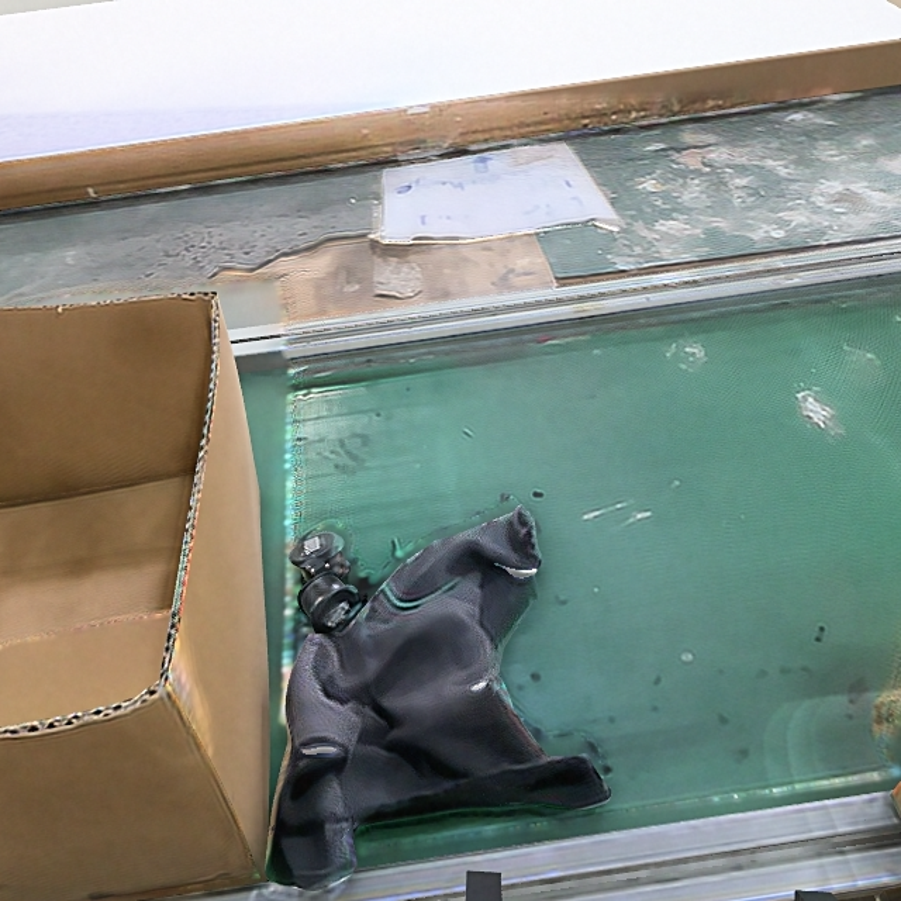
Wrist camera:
Along the viewing direction, how far away is the black component at column 307, row 556?
532 mm, roughly.
fingertips to the dark grey cloth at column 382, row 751, forward component along the tool axis only?
About 262 mm, forward only.
Determine how far the end effector tips are from pixel column 666, row 852.
Something like 232 mm.
Robot, how far forward along the tool axis is pixel column 211, row 838 from your fingertips?
Around 187 mm forward.
Distance between end-effector fingertips and pixel column 683, row 475?
roughly 439 mm
Is the dark grey cloth sitting left or right of the fingertips?
Hmm, left.
how far is the black component at column 307, row 556 off the gripper centerline, left or right?
Best guess: 149 mm left.
